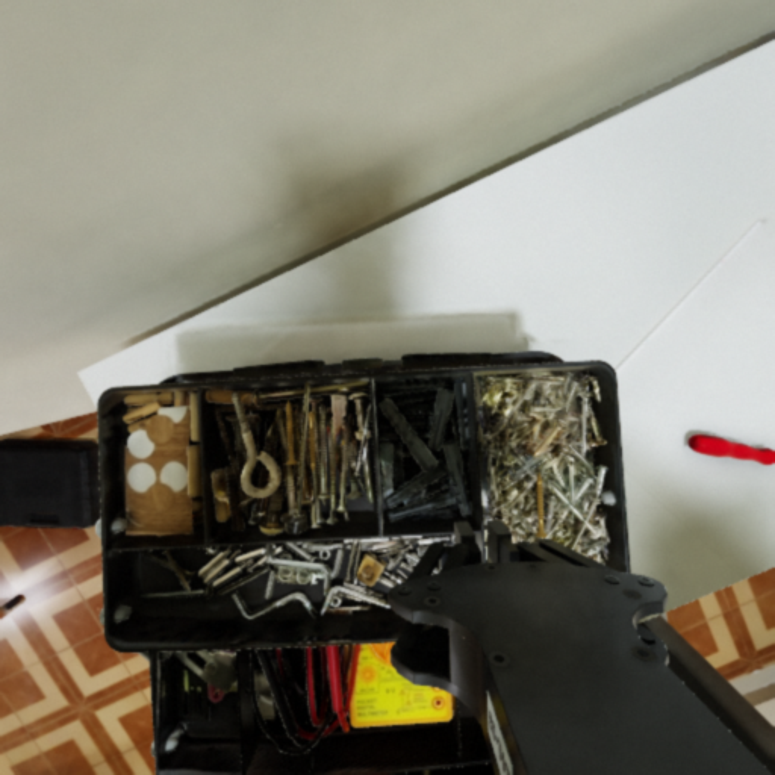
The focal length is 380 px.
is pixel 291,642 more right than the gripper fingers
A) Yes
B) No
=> B) No
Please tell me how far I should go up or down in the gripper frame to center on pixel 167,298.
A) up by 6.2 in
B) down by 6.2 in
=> A) up by 6.2 in
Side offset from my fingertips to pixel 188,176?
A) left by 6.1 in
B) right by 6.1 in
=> A) left by 6.1 in
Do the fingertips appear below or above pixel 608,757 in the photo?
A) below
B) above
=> B) above
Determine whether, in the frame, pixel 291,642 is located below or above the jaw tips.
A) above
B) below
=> B) below
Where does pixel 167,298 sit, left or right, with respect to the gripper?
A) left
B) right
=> A) left
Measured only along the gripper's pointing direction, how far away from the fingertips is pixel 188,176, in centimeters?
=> 2.3 cm
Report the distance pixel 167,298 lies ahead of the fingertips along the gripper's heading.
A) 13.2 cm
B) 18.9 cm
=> B) 18.9 cm
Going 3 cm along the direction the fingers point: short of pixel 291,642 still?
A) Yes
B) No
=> B) No
